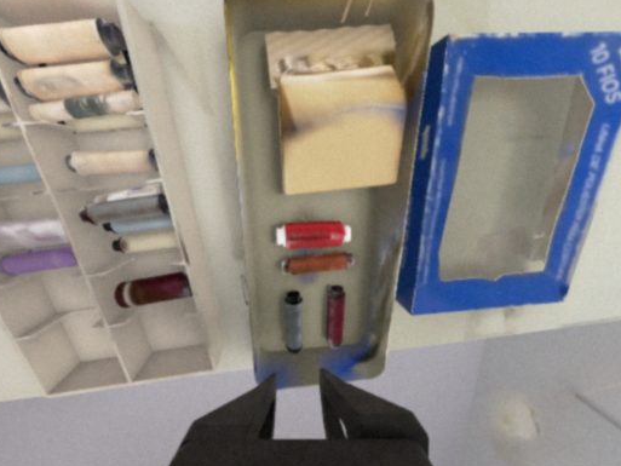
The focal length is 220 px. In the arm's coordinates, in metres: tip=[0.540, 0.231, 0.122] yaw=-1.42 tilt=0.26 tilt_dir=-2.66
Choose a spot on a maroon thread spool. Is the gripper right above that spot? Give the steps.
Maroon thread spool: at (333, 305)
Spot straight below the gripper: (290, 321)
Gap right in the picture ≈ 0.039 m
Gap up in the picture ≈ 0.014 m
Picture right, in the arm's axes = (cos(yaw), sin(yaw)) = (cos(-1.42), sin(-1.42)) = (0.150, -0.989)
Picture up, in the arm's axes = (-sin(yaw), cos(yaw)) = (0.989, 0.150)
Move = gap right × picture right + gap up × picture up = 0.039 × (0.150, -0.989) + 0.014 × (0.989, 0.150) = (0.020, -0.036) m
Goal = tip + move = (0.540, 0.231) + (0.020, -0.036) = (0.560, 0.195) m
Distance to move = √(0.020² + (-0.036)²) = 0.041 m
Lined up (within 0.02 m)? 0.041 ≥ 0.02, so no
